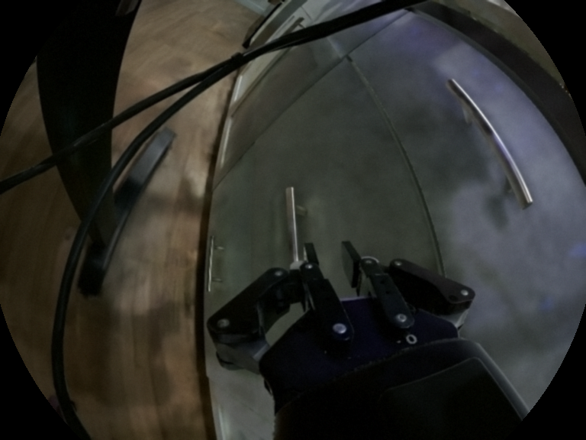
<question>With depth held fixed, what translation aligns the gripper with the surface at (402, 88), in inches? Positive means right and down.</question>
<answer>4.3, -6.8</answer>
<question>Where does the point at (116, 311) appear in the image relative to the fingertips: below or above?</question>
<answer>below</answer>
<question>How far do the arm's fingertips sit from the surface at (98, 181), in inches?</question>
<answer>13.7</answer>
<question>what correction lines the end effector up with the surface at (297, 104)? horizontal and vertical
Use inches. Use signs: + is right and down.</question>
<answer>-0.4, -7.5</answer>
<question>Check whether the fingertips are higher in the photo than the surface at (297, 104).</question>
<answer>no</answer>
